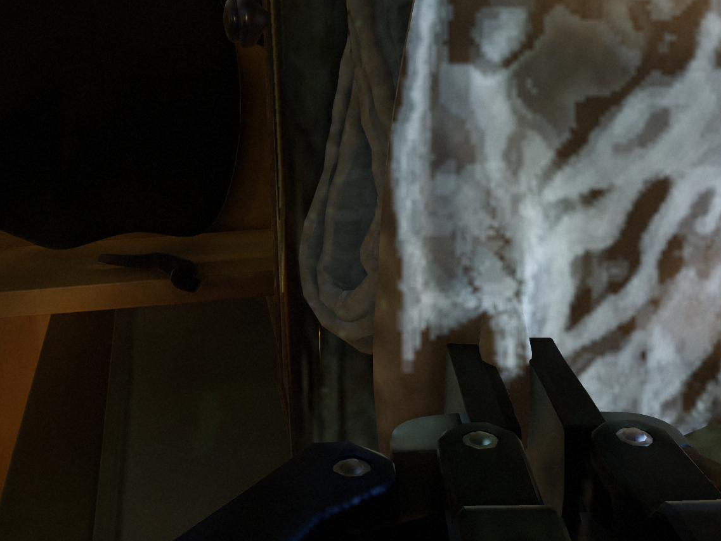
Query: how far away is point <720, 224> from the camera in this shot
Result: Approx. 0.223 metres.
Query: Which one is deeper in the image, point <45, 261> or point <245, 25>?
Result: Point <45, 261>.
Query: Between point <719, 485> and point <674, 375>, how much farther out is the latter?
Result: Approx. 0.108 metres.
